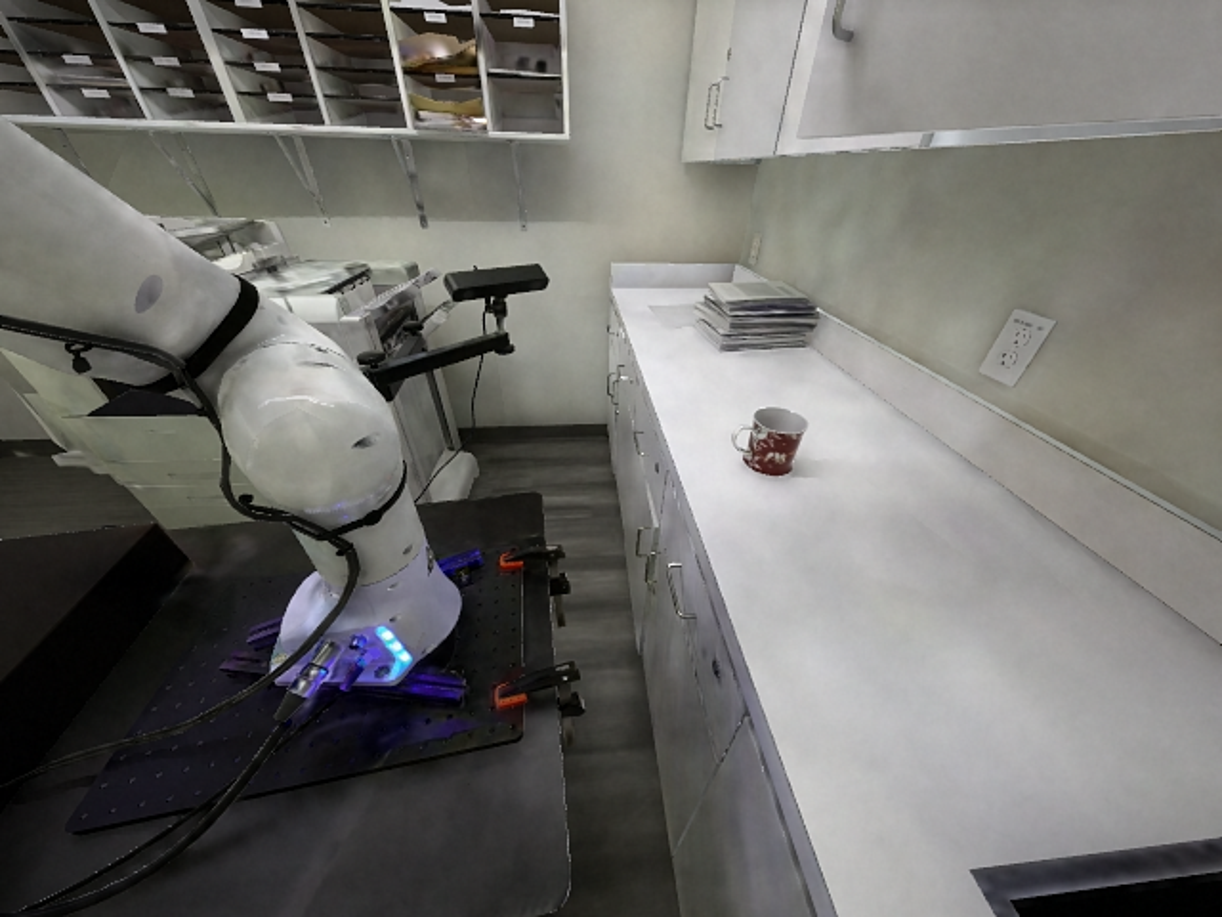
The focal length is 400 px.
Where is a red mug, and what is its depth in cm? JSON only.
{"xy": [766, 442], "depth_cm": 69.3}
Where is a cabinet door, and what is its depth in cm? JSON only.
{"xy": [682, 719], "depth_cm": 73.1}
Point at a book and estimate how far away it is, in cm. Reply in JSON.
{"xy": [747, 289], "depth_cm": 125.0}
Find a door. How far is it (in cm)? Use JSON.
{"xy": [715, 854], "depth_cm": 57.0}
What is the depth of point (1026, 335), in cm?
69.1
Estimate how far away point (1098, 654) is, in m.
0.463
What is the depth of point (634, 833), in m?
0.966
